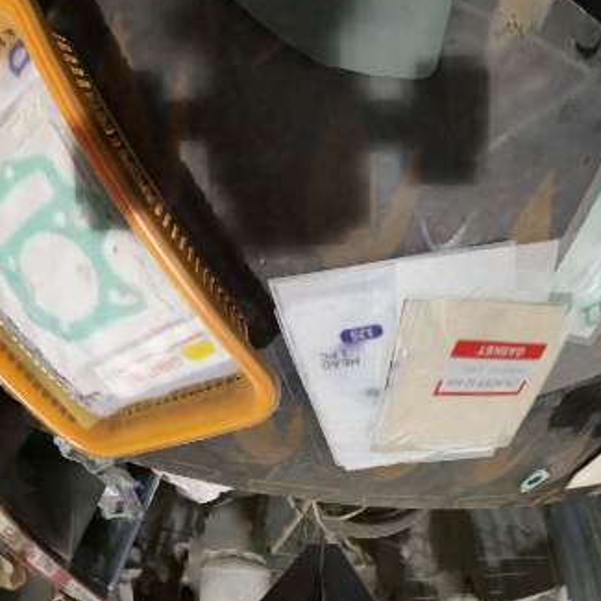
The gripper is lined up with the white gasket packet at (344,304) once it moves 0.3 inches right and 1.2 inches up.
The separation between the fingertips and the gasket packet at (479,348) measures 7.9 inches.
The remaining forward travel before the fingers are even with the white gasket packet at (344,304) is 6.4 inches.
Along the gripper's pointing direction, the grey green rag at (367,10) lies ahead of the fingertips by 3.4 inches.
